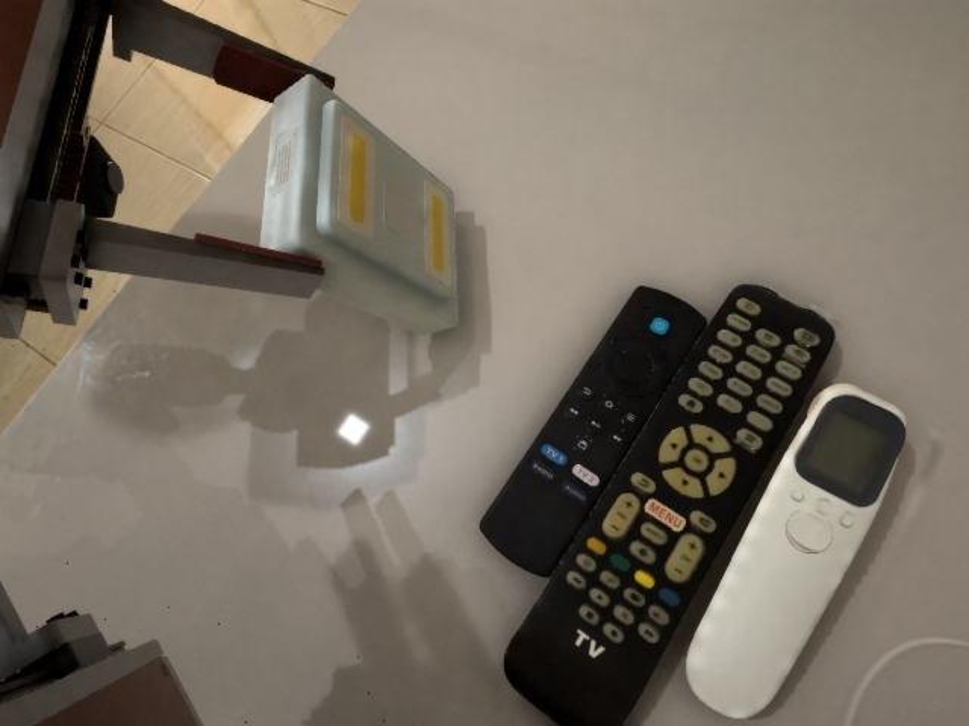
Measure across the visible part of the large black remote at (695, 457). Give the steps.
Physical size ≈ 20.7 cm
Opposite edges: (548, 716), (786, 299)
Apparent size = √((786 − 548)² + (716 − 299)²) = 480 px
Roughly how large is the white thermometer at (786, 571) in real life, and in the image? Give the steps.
Physical size ≈ 13.5 cm
Opposite edges: (717, 710), (874, 396)
Apparent size = √((874 − 717)² + (710 − 396)²) = 351 px
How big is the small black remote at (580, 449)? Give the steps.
Physical size ≈ 14.3 cm
Opposite edges: (508, 559), (681, 299)
Apparent size = √((681 − 508)² + (559 − 299)²) = 312 px
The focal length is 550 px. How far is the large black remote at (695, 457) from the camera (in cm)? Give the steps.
Distance from the camera = focal length × physical size / apparent size = 550 × 20.7 / 480 = 23.7 cm
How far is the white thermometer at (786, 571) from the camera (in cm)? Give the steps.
Distance from the camera = focal length × physical size / apparent size = 550 × 13.5 / 351 = 21.2 cm
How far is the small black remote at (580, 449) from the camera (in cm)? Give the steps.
Distance from the camera = focal length × physical size / apparent size = 550 × 14.3 / 312 = 25.2 cm
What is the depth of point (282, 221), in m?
0.202
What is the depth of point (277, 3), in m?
1.514
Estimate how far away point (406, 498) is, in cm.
26.8
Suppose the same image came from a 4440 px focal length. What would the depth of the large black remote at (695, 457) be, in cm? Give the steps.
Distance from the camera = focal length × physical size / apparent size = 4440 × 20.7 / 480 = 191.5 cm
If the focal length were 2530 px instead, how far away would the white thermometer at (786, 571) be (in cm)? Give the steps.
Distance from the camera = focal length × physical size / apparent size = 2530 × 13.5 / 351 = 97.3 cm
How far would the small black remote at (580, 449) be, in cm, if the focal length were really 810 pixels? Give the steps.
Distance from the camera = focal length × physical size / apparent size = 810 × 14.3 / 312 = 37.1 cm
